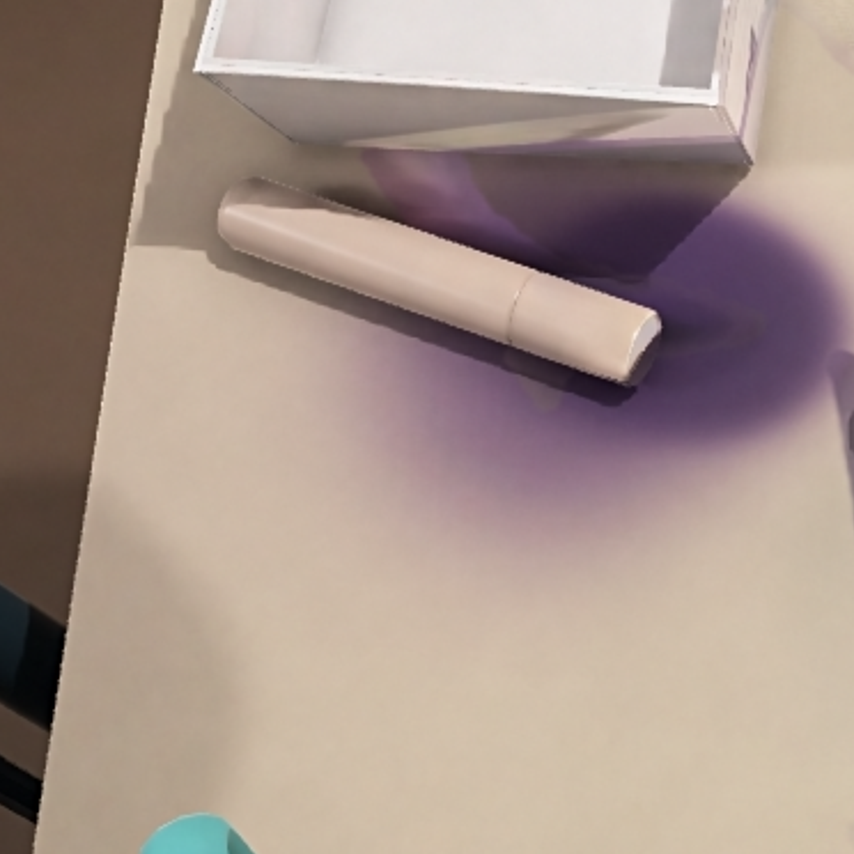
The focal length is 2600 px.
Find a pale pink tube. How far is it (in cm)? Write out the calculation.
Pixel: (441, 290)
Edge pixels: (220, 204), (656, 353)
Size in the image = sqrt((656 - 220)^2 + (353 - 204)^2) = 461 px
Physical size ≈ 15.9 cm
Distance from the camera = focal length * physical size / size in the image = 2600 * 15.9 / 461 = 89.7 cm
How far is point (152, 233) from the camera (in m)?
0.899
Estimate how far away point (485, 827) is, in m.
0.768
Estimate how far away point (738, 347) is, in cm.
84.9
